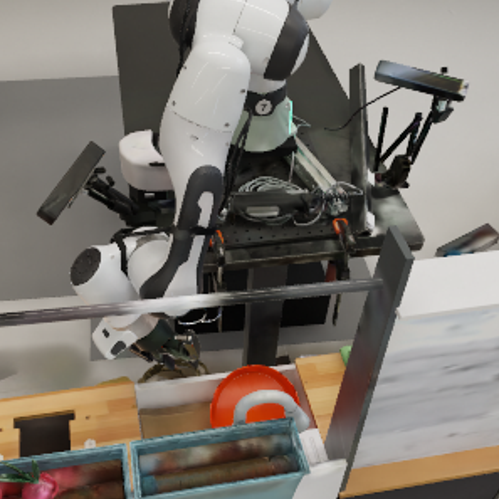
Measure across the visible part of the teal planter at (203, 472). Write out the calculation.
Actual span ~ 26.5 cm
Edge pixels: (132, 484), (305, 456)
Span in the image = sqrt((305 - 132)**2 + (484 - 456)**2) = 175 px
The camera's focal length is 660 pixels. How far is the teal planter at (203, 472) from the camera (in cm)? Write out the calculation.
Depth = focal length * actual span / span in the image = 660 * 26.5 / 175 = 99.9 cm
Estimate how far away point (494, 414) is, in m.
1.11
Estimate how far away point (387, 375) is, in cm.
95.3
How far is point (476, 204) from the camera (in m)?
2.57
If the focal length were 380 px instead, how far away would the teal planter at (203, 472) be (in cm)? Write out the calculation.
Depth = focal length * actual span / span in the image = 380 * 26.5 / 175 = 57.5 cm
